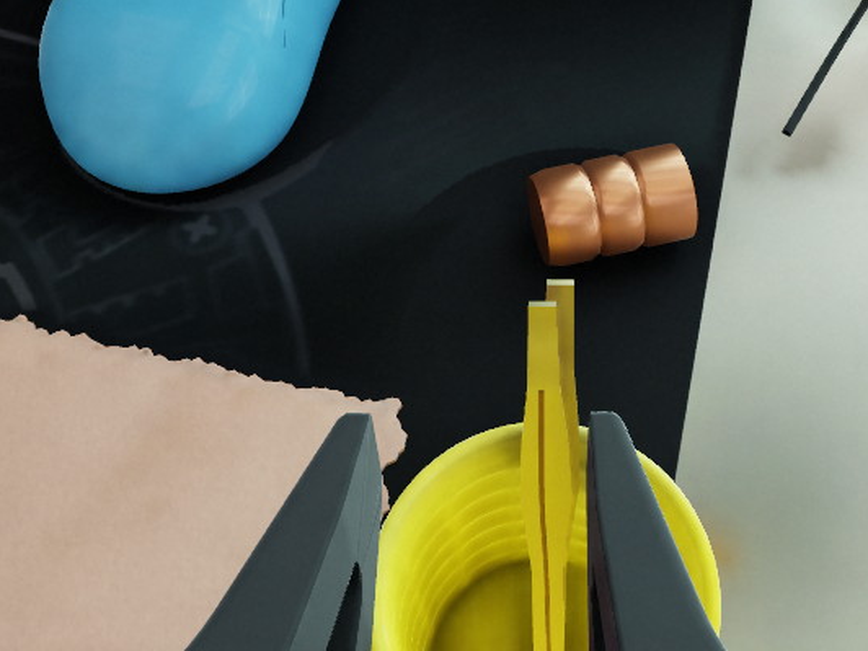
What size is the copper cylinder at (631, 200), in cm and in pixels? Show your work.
Real size ≈ 3.7 cm
Endpoints: (531, 222), (693, 188)
Size in the image = sqrt((693 - 531)^2 + (222 - 188)^2) = 166 px
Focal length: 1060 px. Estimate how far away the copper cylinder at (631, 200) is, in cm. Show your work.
Distance from the camera = focal length * real size / size in the image = 1060 * 3.7 / 166 = 23.6 cm
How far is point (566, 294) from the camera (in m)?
0.136
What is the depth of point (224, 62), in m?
0.238
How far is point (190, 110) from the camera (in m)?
0.237
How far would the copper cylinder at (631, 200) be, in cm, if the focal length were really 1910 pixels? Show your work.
Distance from the camera = focal length * real size / size in the image = 1910 * 3.7 / 166 = 42.6 cm
